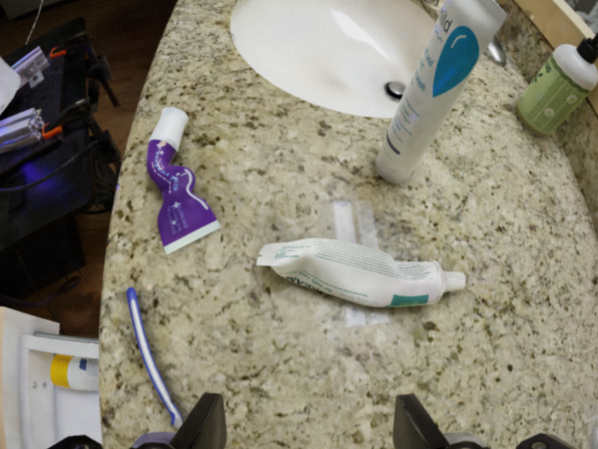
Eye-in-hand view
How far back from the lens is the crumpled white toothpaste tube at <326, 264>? 0.229 metres.
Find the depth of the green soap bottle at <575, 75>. 0.250 metres.
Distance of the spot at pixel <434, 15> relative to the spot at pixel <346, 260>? 0.495 metres.
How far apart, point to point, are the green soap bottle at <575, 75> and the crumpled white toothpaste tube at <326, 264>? 0.351 metres.
